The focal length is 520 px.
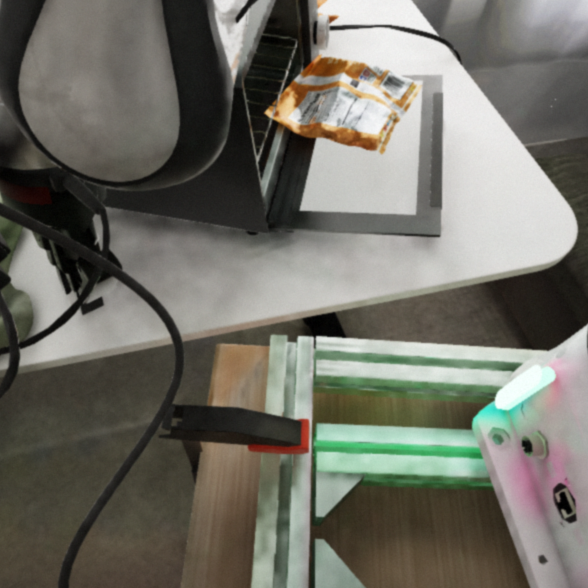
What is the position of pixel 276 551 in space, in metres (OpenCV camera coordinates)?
(-0.012, 0.181, 0.364)

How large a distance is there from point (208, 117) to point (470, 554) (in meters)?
0.368

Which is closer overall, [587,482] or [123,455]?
[587,482]

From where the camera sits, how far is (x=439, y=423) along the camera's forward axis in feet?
1.486

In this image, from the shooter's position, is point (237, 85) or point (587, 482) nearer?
point (587, 482)

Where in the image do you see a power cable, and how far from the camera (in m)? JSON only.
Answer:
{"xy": [444, 42], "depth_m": 0.761}

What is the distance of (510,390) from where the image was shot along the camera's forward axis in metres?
0.364

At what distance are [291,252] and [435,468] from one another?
0.868ft

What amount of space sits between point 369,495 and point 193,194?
1.041ft

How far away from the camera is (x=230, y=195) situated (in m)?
0.497

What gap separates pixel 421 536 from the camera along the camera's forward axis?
40.0 centimetres

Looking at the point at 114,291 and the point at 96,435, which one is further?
the point at 96,435

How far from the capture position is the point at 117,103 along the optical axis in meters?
0.193

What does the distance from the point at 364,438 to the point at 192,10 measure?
320 mm

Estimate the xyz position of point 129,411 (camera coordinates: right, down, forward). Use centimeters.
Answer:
(-38.9, 27.7, 121.6)

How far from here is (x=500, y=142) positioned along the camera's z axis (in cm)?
67.9

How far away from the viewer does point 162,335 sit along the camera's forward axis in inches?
19.35

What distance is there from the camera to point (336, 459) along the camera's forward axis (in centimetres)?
39.2
